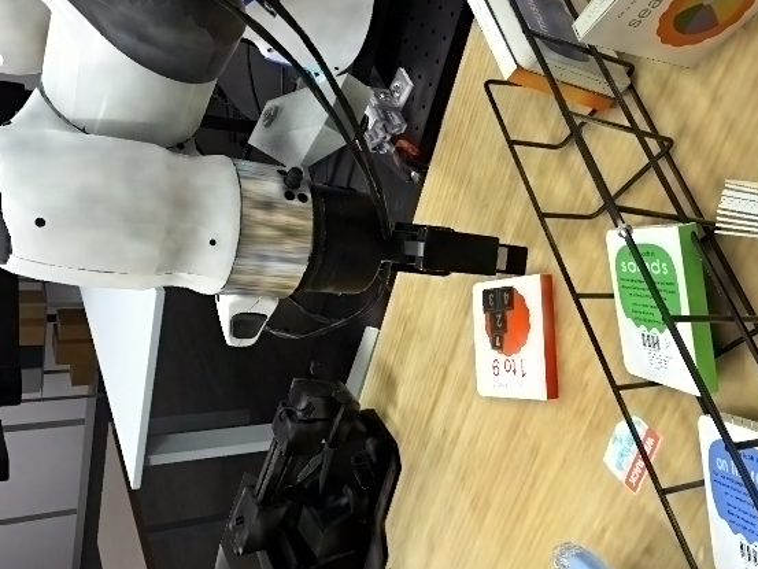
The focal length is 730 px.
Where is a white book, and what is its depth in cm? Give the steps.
Position in the image: (506, 327)
Edge pixels: (511, 278), (518, 397)
Span in the image = √((518 − 511)² + (397 − 278)²) = 119 px
Real span ≈ 9.8 cm
Distance = focal length × real span ÷ span in the image = 730 × 9.8 ÷ 119 = 60.1 cm
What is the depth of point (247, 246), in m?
0.43
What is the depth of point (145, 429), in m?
2.16
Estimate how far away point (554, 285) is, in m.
0.58
